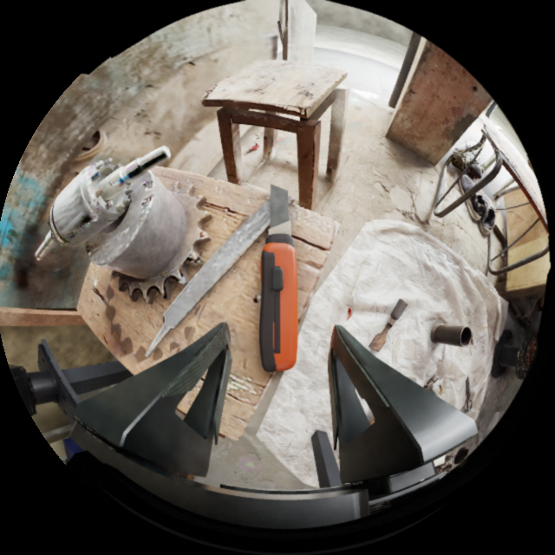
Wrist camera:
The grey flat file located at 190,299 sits 17.3 centimeters from the camera.
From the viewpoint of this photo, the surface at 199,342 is 7.3 centimeters away.
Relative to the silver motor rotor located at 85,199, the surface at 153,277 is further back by 9.6 centimeters.
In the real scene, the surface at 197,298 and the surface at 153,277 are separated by 5.6 centimeters, point to point.
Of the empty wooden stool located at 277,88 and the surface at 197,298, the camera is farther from the empty wooden stool located at 277,88.
